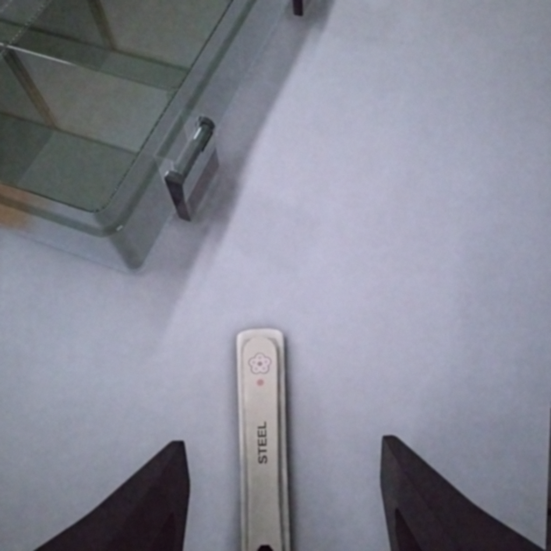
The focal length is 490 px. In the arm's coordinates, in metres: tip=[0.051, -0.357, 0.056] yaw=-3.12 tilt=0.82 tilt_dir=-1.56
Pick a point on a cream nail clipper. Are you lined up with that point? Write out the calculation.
Cream nail clipper: at (260, 415)
Where the gripper would land, going straight down: (284, 467)
Offset right in the picture ≈ -0.007 m
Offset up in the picture ≈ 0.013 m
Picture right, in the arm's axes = (cos(yaw), sin(yaw)) = (cos(-3.12), sin(-3.12)) = (-1.000, -0.022)
Picture up, in the arm's axes = (-sin(yaw), cos(yaw)) = (0.022, -1.000)
Move = offset right × picture right + offset up × picture up = -0.007 × (-1.000, -0.022) + 0.013 × (0.022, -1.000) = (0.007, -0.013) m
Goal = tip + move = (0.051, -0.357) + (0.007, -0.013) = (0.058, -0.370) m
Distance to move = √(0.007² + (-0.013)²) = 0.015 m
Lined up (within 0.02 m)? 0.015 < 0.02, so yes
